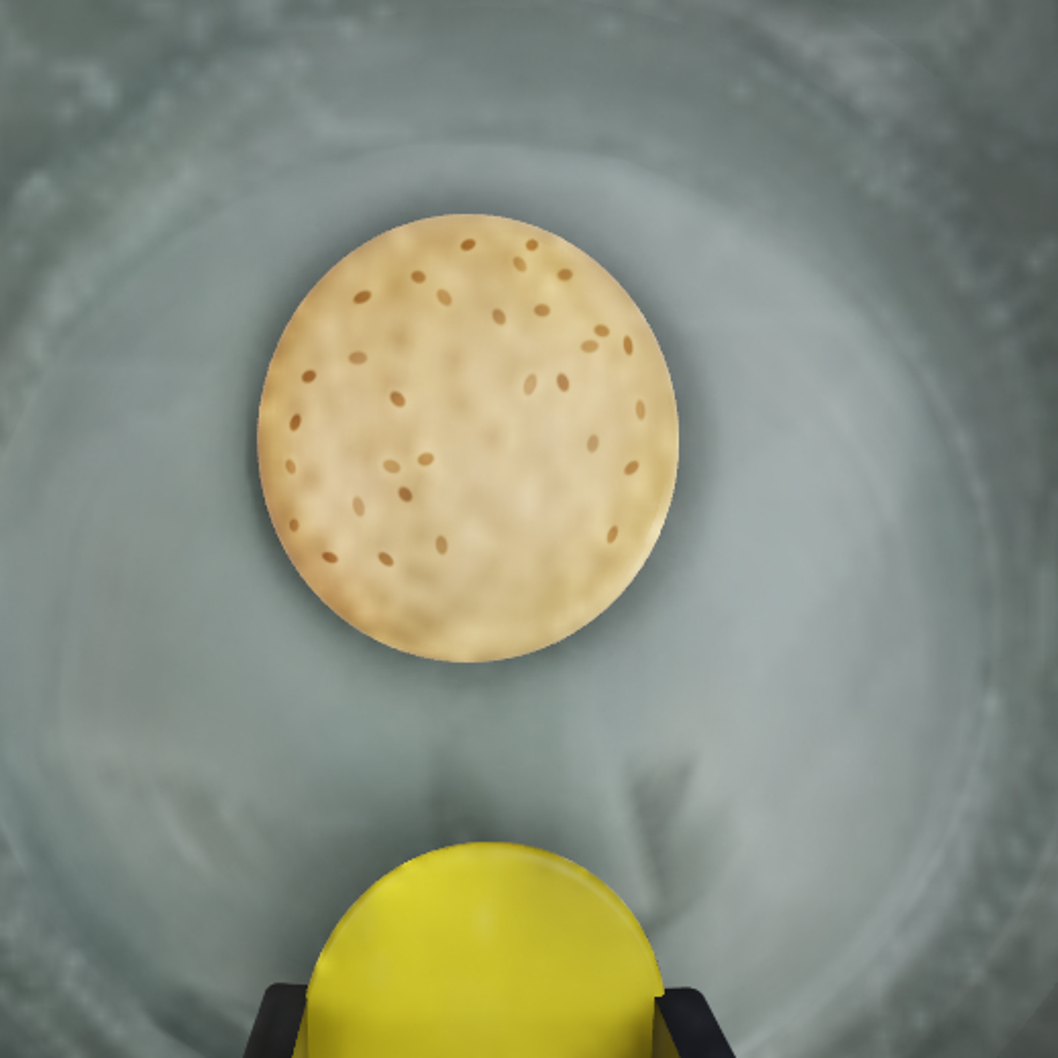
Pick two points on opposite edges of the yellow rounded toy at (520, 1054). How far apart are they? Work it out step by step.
True size ≈ 5.0 cm
Edges: (308, 1054), (650, 1054)
Size in pixels = 650 - 308 = 342 px
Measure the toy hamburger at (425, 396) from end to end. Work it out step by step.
True size ≈ 6.3 cm
Edges: (314, 285), (621, 593)
Size in pixels = √((621 - 314)² + (593 - 285)²) = 435 px
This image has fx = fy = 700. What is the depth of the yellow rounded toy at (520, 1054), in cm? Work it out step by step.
Distance from the camera = focal length · true size / size in pixels = 700 · 5.0 / 342 = 10.2 cm
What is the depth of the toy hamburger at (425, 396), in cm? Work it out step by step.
Distance from the camera = focal length · true size / size in pixels = 700 · 6.3 / 435 = 10.1 cm
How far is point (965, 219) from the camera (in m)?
0.105
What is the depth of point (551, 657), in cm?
12.4
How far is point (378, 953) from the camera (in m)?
0.099
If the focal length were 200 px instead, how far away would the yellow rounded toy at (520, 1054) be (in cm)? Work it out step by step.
Distance from the camera = focal length · true size / size in pixels = 200 · 5.0 / 342 = 2.9 cm
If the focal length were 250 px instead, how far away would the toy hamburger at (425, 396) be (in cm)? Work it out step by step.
Distance from the camera = focal length · true size / size in pixels = 250 · 6.3 / 435 = 3.6 cm
